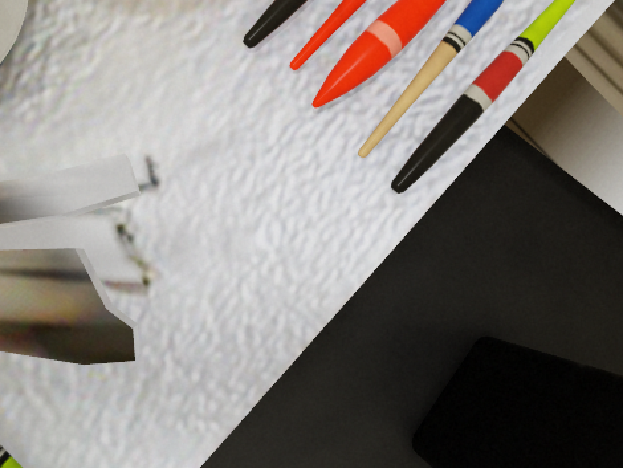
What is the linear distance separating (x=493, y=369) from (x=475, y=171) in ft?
0.71

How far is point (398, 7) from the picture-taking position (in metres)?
0.25

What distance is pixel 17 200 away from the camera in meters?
0.15

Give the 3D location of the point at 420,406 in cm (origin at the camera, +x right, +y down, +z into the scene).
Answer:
(11.7, 18.5, 77.3)

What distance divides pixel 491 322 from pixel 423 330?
77 mm

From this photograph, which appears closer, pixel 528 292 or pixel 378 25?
pixel 378 25

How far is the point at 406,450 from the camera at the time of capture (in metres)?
0.77

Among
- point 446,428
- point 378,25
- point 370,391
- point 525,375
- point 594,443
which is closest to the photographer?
point 378,25

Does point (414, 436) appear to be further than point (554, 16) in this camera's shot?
Yes

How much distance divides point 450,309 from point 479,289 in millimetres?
40

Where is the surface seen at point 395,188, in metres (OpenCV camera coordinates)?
(0.030, -0.016, 0.256)

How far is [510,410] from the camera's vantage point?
0.63 m

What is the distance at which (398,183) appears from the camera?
0.839ft

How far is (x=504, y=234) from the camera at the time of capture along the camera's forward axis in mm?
794

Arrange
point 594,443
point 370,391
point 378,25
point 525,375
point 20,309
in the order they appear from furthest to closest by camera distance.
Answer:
point 370,391, point 525,375, point 594,443, point 378,25, point 20,309

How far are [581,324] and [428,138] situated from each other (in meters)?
0.62

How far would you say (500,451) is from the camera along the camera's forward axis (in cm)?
60.8

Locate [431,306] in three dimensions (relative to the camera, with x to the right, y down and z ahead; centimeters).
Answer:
(13.0, 7.9, 77.7)

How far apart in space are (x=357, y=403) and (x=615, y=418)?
0.996 feet

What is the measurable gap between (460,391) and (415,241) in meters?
0.16

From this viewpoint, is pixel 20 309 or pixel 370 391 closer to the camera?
pixel 20 309

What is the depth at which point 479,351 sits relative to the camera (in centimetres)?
76.0

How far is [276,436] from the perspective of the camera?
0.74 meters
